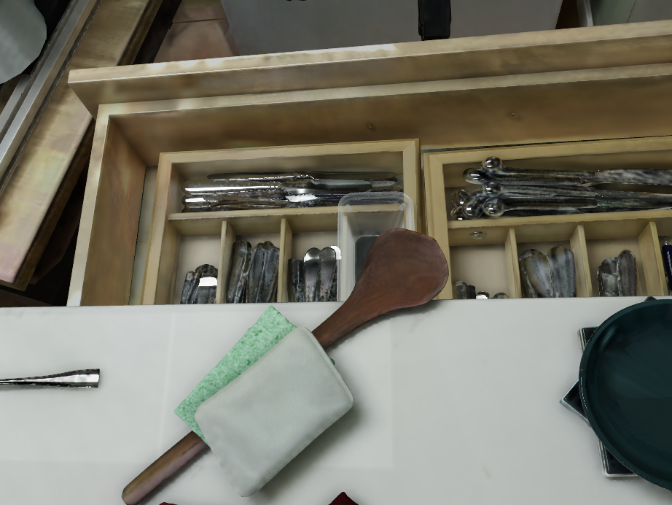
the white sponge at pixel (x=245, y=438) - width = 6.8 cm
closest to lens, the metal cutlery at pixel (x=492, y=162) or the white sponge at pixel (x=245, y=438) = the white sponge
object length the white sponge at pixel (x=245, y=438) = 10.5 cm
